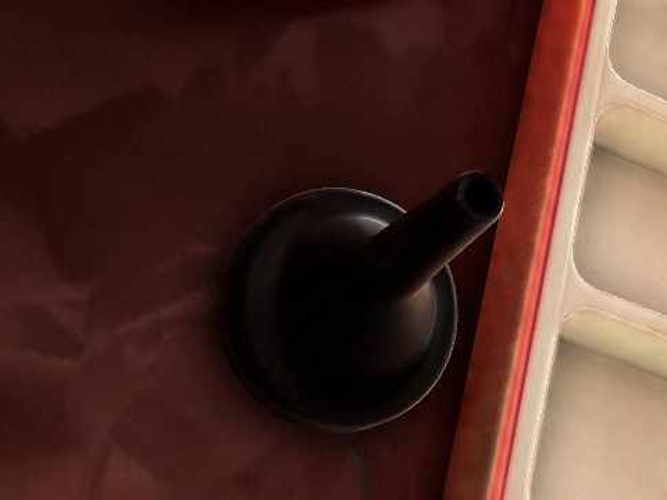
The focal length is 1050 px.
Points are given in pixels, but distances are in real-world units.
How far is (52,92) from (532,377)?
0.317 feet

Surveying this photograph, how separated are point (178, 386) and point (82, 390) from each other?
16mm

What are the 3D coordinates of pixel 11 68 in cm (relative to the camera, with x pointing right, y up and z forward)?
(-5.5, 3.1, 18.3)

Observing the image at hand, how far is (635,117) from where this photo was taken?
0.204 m

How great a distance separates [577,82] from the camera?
0.197 meters

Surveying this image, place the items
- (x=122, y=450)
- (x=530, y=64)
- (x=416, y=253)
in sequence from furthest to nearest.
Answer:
1. (x=530, y=64)
2. (x=122, y=450)
3. (x=416, y=253)

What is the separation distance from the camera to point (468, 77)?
0.702 feet

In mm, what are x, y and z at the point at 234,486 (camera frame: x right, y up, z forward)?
(-17, -40, 176)

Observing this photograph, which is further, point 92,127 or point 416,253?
point 92,127

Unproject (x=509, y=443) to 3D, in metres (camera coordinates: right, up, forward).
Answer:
(0.029, -0.032, 0.173)

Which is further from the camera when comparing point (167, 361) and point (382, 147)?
point (382, 147)

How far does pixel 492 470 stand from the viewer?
0.171 metres

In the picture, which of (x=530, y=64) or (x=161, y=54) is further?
(x=530, y=64)

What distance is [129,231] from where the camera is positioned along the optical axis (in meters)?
0.182

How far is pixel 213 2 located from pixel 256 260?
54 mm

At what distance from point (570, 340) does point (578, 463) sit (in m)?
0.023

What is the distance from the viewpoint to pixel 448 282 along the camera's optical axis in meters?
0.189

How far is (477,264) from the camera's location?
0.665ft

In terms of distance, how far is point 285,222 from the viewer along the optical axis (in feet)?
0.595

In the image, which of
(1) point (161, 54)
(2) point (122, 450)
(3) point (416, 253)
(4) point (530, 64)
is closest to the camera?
(3) point (416, 253)

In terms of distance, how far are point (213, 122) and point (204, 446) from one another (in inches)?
2.30

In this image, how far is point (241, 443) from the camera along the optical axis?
0.584 feet

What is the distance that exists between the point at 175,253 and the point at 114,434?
0.033 metres
